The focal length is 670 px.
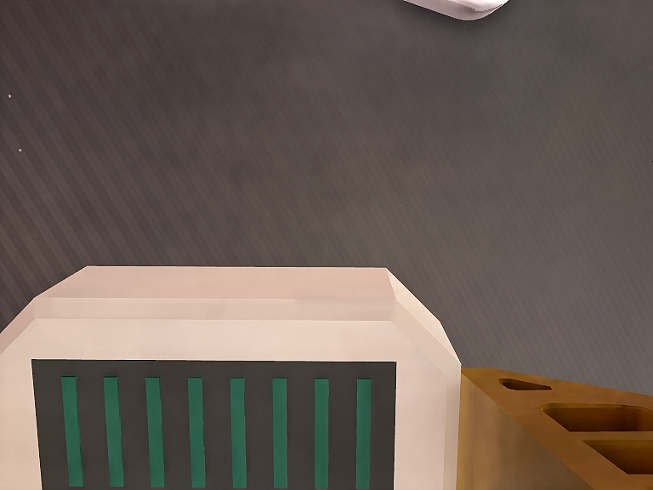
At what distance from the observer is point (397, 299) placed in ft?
0.266

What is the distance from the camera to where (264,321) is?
3.09 inches

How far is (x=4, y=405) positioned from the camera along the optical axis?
81 millimetres

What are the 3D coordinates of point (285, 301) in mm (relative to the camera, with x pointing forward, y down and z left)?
(80, 7, 5)

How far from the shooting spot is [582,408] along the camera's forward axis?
0.072m

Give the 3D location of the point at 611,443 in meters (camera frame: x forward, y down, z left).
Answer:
(0.059, 0.017, -0.025)

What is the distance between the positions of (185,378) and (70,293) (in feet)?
0.058

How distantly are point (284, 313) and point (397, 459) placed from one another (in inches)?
0.89

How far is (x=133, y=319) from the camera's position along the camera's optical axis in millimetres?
79

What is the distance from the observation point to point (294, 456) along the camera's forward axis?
0.267ft

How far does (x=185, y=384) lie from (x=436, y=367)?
30 millimetres

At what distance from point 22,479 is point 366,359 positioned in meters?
0.045

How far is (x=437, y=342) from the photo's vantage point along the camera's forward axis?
81mm

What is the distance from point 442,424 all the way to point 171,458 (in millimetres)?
33

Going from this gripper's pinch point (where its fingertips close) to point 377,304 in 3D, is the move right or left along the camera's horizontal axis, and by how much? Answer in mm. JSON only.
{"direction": "right", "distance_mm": 19}

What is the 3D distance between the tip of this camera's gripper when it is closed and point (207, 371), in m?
0.017

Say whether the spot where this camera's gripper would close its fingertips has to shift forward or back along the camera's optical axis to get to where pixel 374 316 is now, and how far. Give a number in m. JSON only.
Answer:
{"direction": "back", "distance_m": 0.017}

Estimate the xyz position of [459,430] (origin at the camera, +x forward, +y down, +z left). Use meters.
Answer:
(0.089, 0.025, -0.018)

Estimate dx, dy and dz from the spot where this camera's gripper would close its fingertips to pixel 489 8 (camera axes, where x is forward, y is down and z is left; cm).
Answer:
(5.0, -7.3, -4.9)

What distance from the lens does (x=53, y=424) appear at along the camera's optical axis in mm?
81

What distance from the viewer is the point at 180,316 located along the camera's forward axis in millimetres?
79
